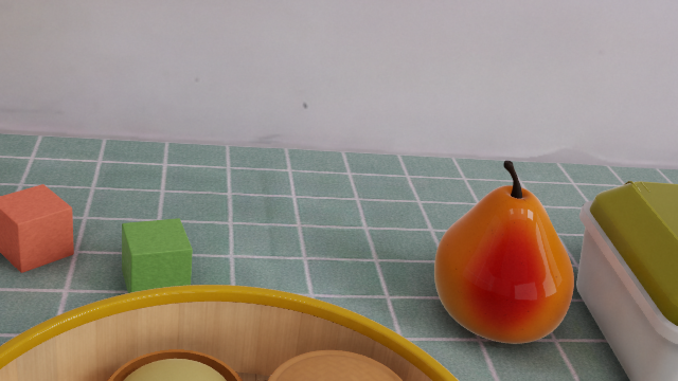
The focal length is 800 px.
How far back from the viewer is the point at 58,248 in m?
0.475

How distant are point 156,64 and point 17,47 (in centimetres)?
9.9

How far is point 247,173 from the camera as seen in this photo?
60.4 cm

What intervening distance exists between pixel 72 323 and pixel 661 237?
1.001 feet

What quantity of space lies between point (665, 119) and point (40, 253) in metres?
0.521

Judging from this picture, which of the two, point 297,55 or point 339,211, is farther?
point 297,55

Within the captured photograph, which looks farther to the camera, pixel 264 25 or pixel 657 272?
pixel 264 25

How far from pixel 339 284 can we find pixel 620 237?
0.167 metres

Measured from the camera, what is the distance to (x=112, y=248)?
49.7 cm

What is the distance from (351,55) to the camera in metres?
0.628

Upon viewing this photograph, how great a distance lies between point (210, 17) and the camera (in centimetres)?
59.7

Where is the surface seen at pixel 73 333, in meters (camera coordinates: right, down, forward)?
(-0.112, 0.061, 0.340)

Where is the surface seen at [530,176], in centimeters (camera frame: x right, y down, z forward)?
(15.7, -1.2, 66.2)

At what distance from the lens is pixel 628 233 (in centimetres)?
45.5

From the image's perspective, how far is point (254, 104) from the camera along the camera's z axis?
637mm

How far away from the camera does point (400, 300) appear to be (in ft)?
1.606
